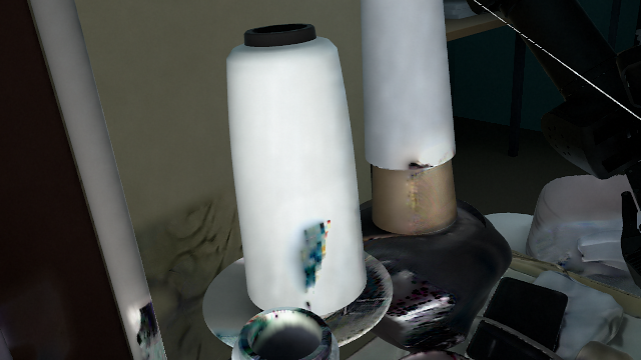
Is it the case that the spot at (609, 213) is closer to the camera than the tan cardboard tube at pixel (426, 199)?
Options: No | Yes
No
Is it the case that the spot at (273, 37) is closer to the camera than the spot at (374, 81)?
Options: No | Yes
Yes
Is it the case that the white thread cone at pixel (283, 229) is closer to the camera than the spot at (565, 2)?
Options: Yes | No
Yes
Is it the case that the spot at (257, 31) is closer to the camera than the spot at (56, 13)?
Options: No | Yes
No
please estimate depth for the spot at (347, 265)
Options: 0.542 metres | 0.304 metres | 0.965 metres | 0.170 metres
0.304 metres
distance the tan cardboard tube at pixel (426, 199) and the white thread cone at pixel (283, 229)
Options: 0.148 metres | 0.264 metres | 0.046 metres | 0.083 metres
0.148 metres
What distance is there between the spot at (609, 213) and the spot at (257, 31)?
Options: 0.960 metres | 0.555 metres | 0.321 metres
0.555 metres
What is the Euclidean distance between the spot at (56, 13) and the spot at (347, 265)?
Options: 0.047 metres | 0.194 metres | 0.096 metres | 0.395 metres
0.194 metres
